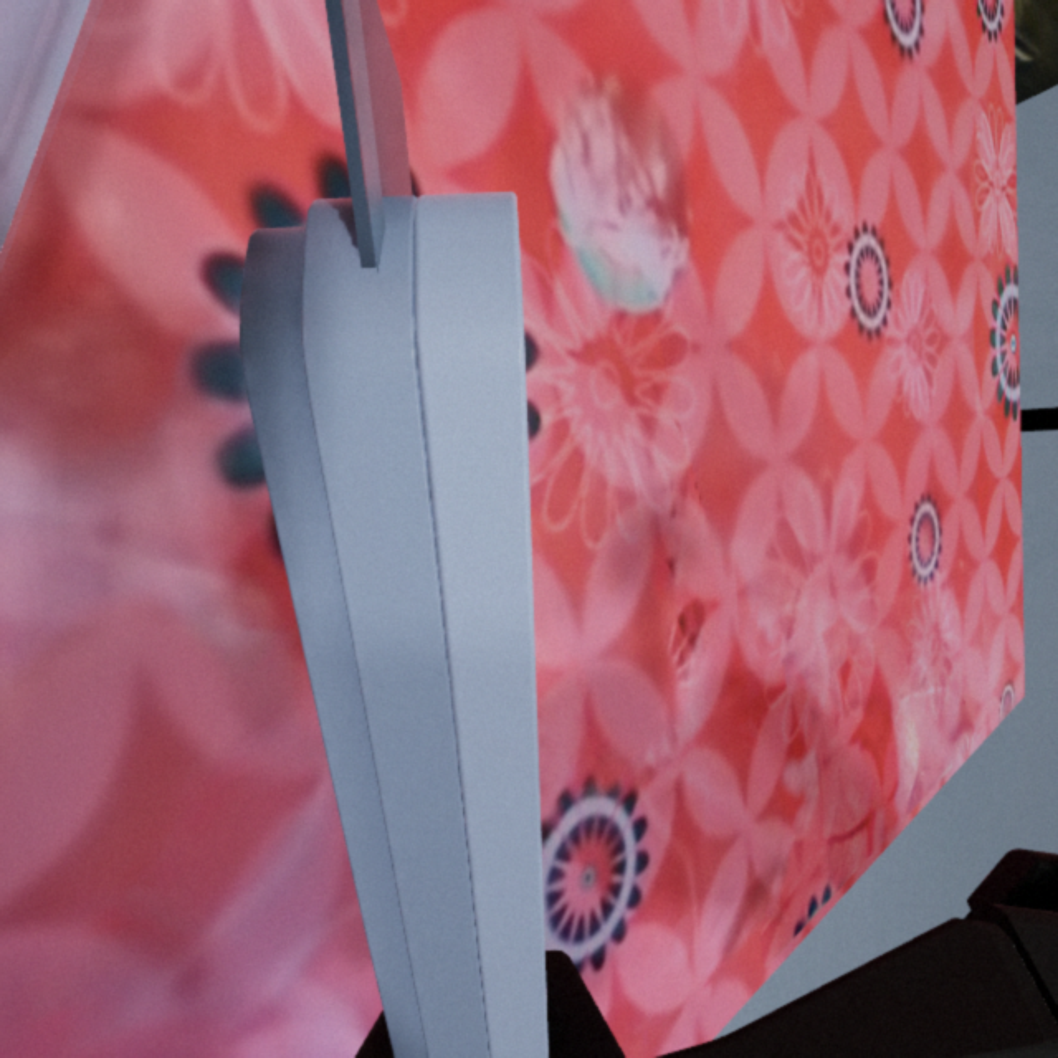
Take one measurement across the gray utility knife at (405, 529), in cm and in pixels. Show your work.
Real size ≈ 1.0 cm
Edge pixels: (277, 535), (530, 525)
Size in pixels = √((530 − 277)² + (535 − 525)²) = 253 px
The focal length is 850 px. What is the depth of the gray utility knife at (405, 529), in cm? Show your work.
Distance from the camera = focal length × real size / size in pixels = 850 × 1.0 / 253 = 3.4 cm
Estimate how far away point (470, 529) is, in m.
0.034
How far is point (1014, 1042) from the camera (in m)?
0.113
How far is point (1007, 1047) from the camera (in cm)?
11.3
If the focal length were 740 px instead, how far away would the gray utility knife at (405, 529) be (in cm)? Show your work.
Distance from the camera = focal length × real size / size in pixels = 740 × 1.0 / 253 = 2.9 cm
